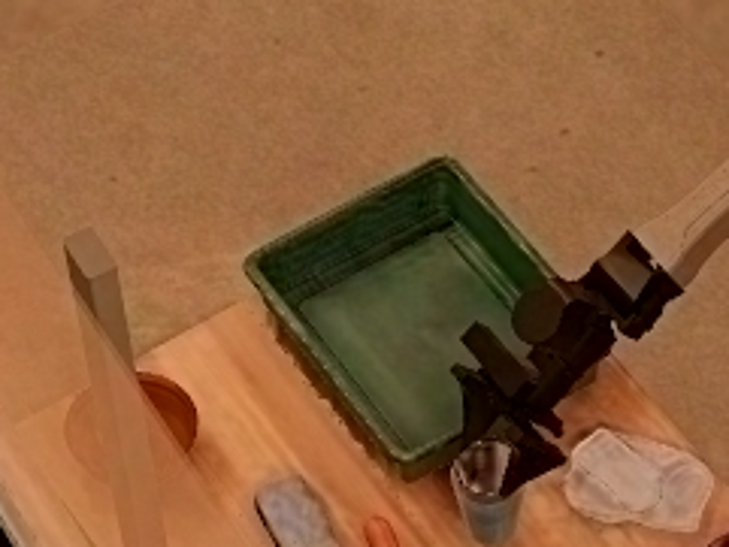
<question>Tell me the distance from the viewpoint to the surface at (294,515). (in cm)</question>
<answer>409 centimeters</answer>
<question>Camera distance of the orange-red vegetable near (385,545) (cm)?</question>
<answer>406 centimeters</answer>
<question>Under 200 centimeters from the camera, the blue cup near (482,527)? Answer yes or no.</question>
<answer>no</answer>
